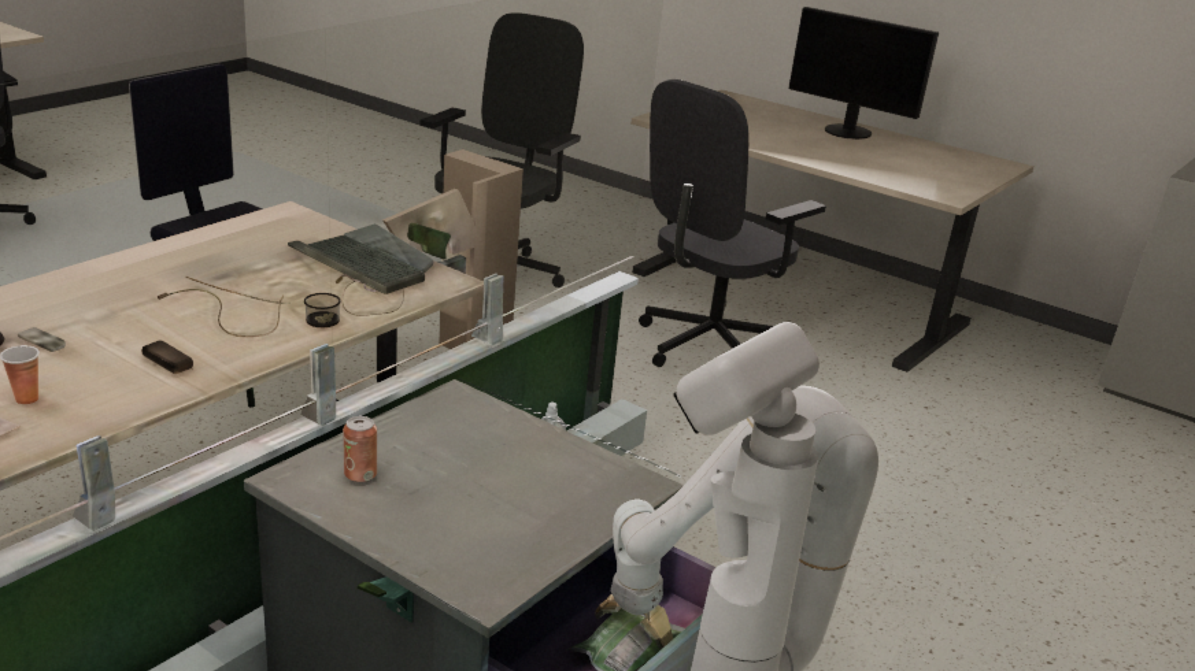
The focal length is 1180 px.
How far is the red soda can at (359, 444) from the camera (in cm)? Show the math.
Physical size: about 13.0 cm
Endpoints: (359, 416), (359, 481)
Size in pixels = 481 - 416 = 65 px
Distance = focal length * physical size / size in pixels = 1180 * 13.0 / 65 = 236.0 cm
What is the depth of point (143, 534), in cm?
240.6
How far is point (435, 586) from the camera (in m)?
2.080
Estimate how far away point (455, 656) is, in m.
2.093
